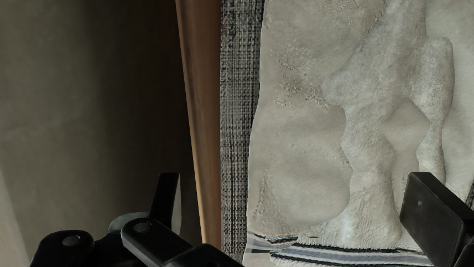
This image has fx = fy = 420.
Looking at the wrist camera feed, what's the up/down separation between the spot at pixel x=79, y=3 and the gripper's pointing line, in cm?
5.9 up

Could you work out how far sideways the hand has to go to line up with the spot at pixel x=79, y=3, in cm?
12.8 left

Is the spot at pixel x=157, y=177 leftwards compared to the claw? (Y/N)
Y

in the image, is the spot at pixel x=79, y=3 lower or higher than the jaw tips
higher

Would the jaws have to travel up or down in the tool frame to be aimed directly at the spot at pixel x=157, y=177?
down

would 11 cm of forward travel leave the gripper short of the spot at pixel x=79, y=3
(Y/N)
Y

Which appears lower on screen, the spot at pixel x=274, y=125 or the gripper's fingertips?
the gripper's fingertips

